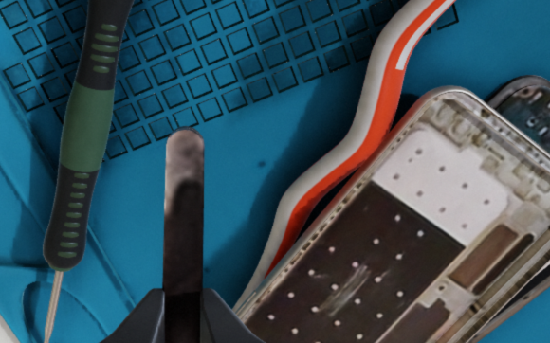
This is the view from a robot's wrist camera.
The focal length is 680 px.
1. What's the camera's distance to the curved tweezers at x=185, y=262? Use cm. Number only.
14.2
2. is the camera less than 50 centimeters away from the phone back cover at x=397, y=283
Yes.
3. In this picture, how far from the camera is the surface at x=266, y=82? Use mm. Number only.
206
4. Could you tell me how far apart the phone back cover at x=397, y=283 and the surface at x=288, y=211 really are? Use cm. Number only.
4.5
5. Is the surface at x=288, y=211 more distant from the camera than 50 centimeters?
No.
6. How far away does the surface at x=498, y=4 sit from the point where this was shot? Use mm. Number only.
204
